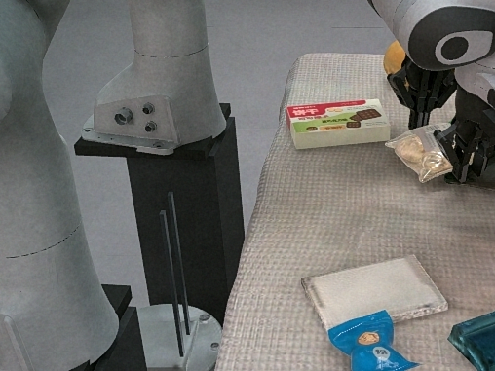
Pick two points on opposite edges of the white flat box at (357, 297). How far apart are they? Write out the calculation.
Real size: about 14.3 cm
Edges: (313, 307), (433, 282)
Size in pixels = sqrt((433 - 313)^2 + (307 - 282)^2) = 123 px
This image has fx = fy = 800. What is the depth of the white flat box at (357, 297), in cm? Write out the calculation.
Distance = focal length * real size / size in pixels = 800 * 14.3 / 123 = 93.0 cm
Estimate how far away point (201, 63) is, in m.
1.20
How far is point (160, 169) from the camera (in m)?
1.24
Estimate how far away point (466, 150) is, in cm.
108.2
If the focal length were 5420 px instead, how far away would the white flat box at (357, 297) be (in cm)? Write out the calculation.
Distance = focal length * real size / size in pixels = 5420 * 14.3 / 123 = 630.1 cm
